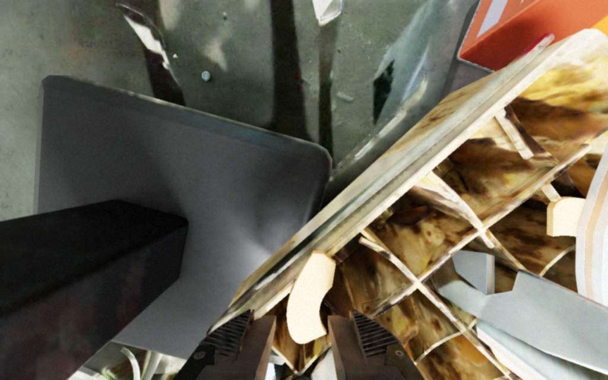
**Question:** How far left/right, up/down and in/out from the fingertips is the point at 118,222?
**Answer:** left: 29.6 cm, up: 7.1 cm and forward: 13.3 cm

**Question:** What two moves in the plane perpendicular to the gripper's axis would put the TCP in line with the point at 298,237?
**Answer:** left: 0.6 cm and up: 5.3 cm

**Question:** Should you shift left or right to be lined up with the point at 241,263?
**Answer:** left

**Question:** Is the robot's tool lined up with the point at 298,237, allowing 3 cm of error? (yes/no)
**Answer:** no

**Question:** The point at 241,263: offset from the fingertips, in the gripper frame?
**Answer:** left: 13.1 cm, down: 2.1 cm and forward: 23.8 cm

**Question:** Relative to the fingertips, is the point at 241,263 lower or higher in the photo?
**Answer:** higher

